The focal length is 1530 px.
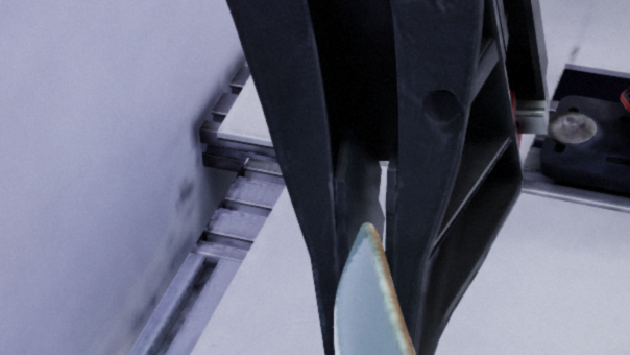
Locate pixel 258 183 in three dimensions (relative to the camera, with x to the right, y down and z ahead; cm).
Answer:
(-3.4, 0.3, 90.9)

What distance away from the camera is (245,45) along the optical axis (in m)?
0.373

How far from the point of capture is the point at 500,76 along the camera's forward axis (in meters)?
0.387

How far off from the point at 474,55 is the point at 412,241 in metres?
0.049

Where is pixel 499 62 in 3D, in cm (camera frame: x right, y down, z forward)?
(4.6, -2.9, 38.2)

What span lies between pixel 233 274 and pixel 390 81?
453 mm

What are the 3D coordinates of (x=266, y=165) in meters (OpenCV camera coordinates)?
(-0.029, -0.007, 0.922)

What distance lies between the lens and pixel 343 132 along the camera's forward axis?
392mm

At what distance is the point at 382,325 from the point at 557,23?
0.734m

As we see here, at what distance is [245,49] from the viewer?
0.374 m

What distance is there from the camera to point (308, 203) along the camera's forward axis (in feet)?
1.260

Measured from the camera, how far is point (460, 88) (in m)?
0.364

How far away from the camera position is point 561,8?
101.4 centimetres

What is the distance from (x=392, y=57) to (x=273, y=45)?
41 mm

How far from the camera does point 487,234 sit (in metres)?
0.417

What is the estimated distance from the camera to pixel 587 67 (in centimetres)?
96.3

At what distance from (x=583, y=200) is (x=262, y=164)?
7.61 inches
